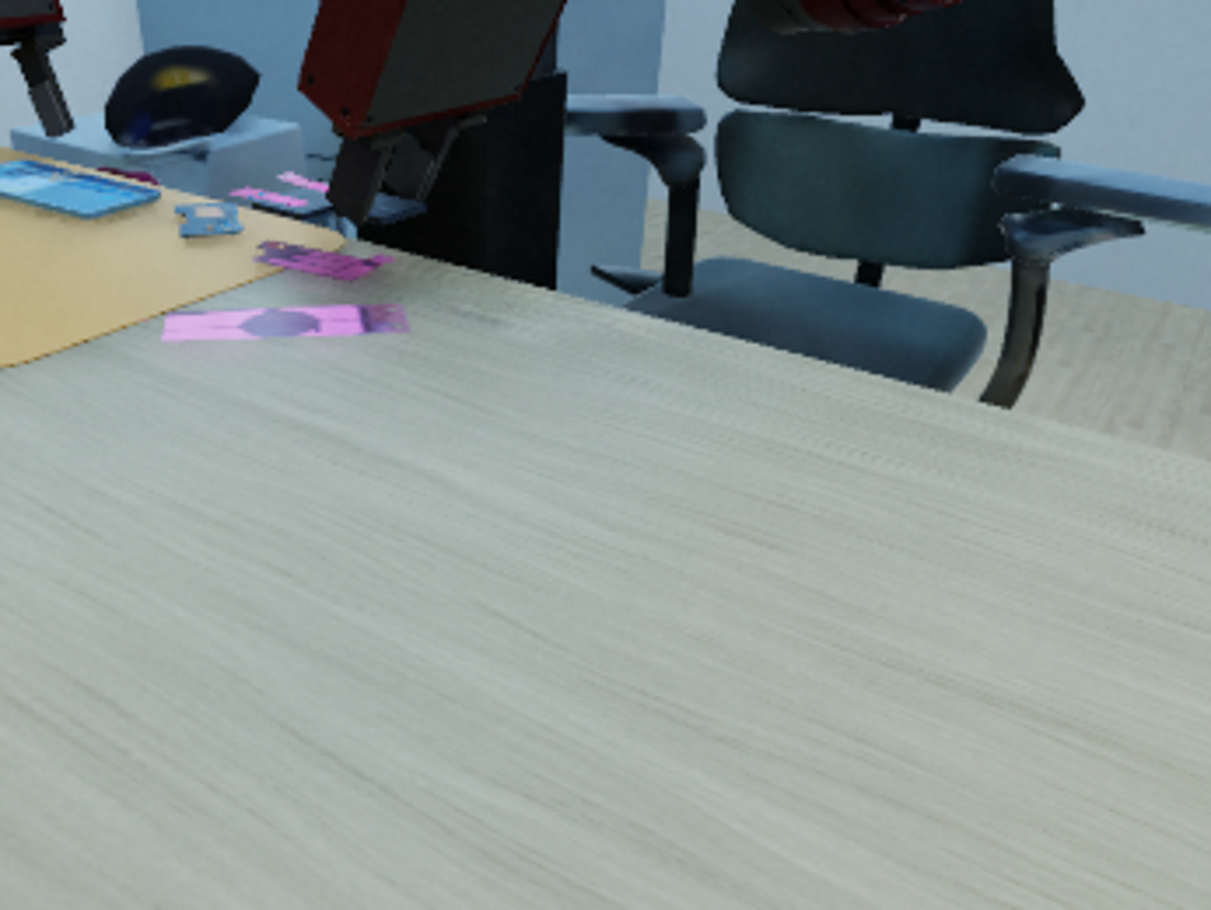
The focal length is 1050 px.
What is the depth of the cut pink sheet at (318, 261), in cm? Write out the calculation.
True size ≈ 7.6 cm
Endpoints: (262, 254), (375, 269)
Size in the image = sqrt((375 - 262)^2 + (269 - 254)^2) = 114 px
Depth = focal length * true size / size in the image = 1050 * 7.6 / 114 = 70.0 cm
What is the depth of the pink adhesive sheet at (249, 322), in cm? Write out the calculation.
True size ≈ 13.4 cm
Endpoints: (165, 325), (405, 318)
Size in the image = sqrt((405 - 165)^2 + (325 - 318)^2) = 240 px
Depth = focal length * true size / size in the image = 1050 * 13.4 / 240 = 58.6 cm
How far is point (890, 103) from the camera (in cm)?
140.7
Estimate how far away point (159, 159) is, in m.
1.681
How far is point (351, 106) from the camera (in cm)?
52.7
